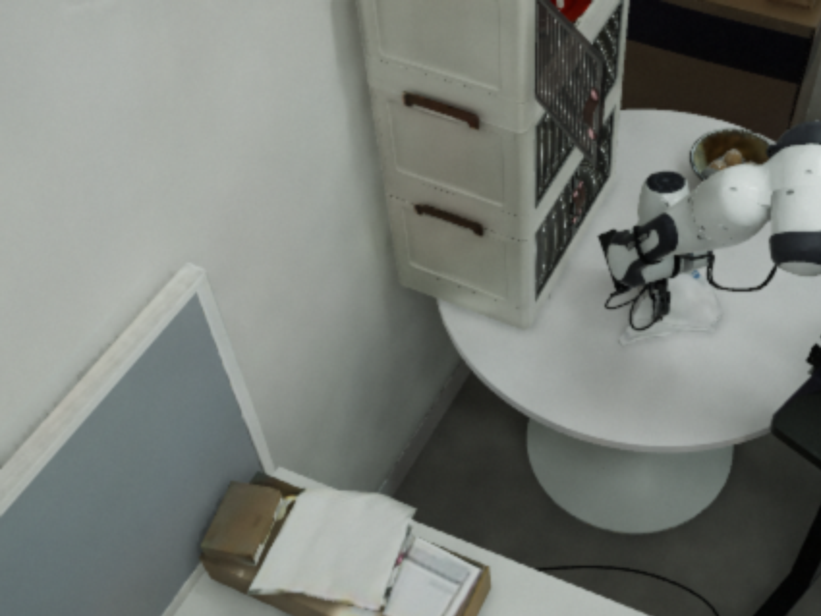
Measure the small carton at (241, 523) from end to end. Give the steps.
Real size: about 13.2 cm
Edges: (226, 559), (258, 484)
Apparent size = sqrt((258 - 226)^2 + (559 - 484)^2) = 82 px
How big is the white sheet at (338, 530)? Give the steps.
Real size: about 18.9 cm
Edges: (315, 596), (353, 490)
Apparent size = sqrt((353 - 315)^2 + (596 - 490)^2) = 113 px
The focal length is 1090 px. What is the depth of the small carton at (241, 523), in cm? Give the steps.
Depth = focal length * real size / apparent size = 1090 * 13.2 / 82 = 175.5 cm
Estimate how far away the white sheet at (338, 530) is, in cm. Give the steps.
Depth = focal length * real size / apparent size = 1090 * 18.9 / 113 = 182.3 cm
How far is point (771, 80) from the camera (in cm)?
288.9
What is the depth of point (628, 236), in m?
1.803
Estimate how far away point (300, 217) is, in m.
1.877
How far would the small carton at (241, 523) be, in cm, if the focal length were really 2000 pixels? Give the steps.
Depth = focal length * real size / apparent size = 2000 * 13.2 / 82 = 322.0 cm
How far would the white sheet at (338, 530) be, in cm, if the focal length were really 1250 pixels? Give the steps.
Depth = focal length * real size / apparent size = 1250 * 18.9 / 113 = 209.1 cm
